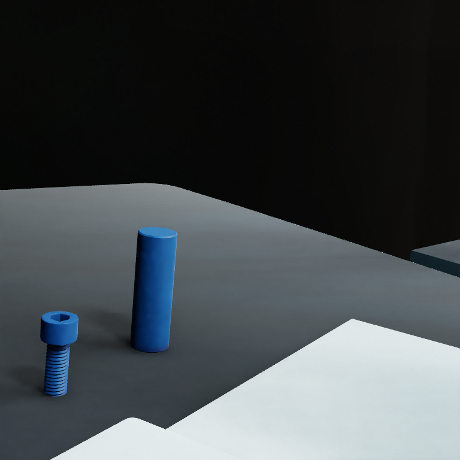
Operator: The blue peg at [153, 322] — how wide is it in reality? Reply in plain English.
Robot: The span of the blue peg at [153, 322] from edge to edge is 1.6cm.
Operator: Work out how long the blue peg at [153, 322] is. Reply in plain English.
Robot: Measured end to end, the blue peg at [153, 322] is approximately 5.1cm.
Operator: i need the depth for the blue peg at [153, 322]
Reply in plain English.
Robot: The depth of the blue peg at [153, 322] is 33.1cm.
